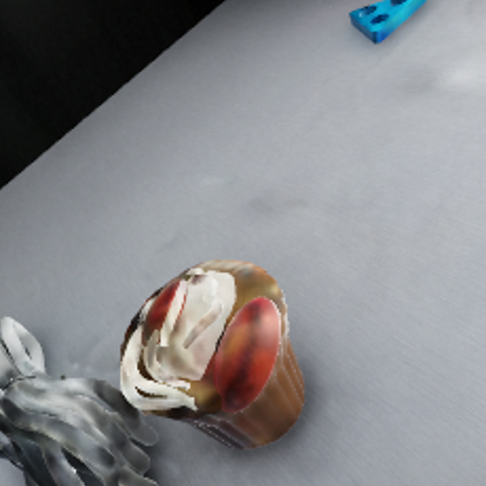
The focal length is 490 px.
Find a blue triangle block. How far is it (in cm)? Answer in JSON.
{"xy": [375, 22], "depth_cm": 35.3}
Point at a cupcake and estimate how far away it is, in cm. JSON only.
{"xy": [178, 343], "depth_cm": 16.2}
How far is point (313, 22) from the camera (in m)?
0.418
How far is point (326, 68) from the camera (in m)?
0.355
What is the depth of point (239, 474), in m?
0.186
